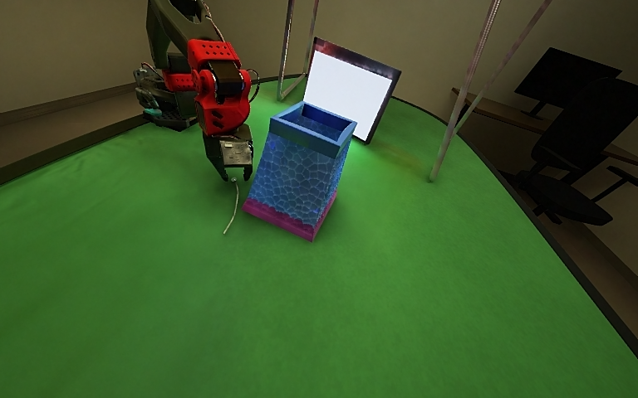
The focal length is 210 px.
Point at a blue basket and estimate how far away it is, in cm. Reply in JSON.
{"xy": [295, 193], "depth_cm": 29.5}
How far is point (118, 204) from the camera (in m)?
0.29
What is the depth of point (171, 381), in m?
0.18
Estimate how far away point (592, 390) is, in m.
0.27
